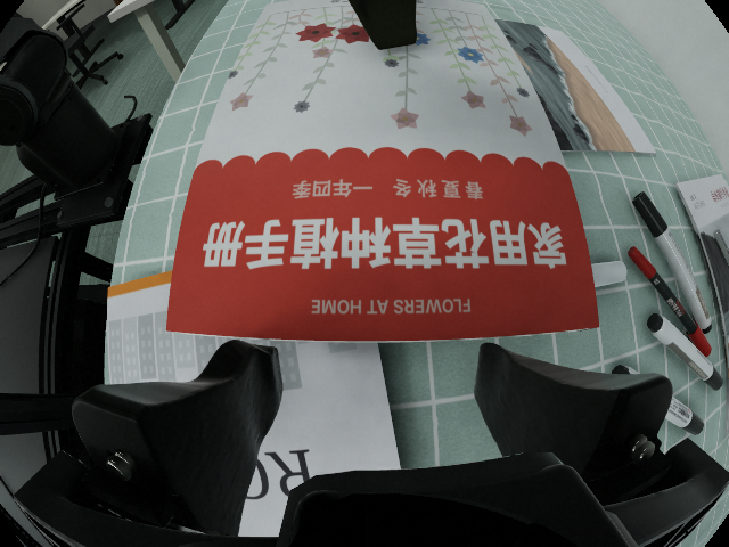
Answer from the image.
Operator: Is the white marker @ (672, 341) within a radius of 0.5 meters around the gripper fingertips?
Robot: yes
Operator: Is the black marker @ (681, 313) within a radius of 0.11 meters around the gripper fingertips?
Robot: no
